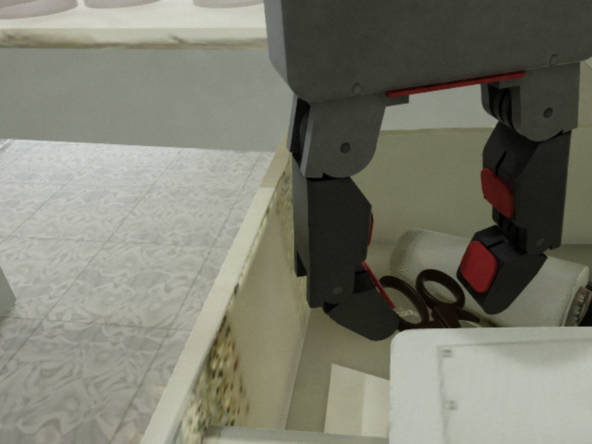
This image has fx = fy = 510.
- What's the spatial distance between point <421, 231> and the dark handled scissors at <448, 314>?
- 137 mm.
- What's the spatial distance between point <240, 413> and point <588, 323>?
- 281 mm.
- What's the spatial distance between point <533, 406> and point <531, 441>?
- 14 mm.
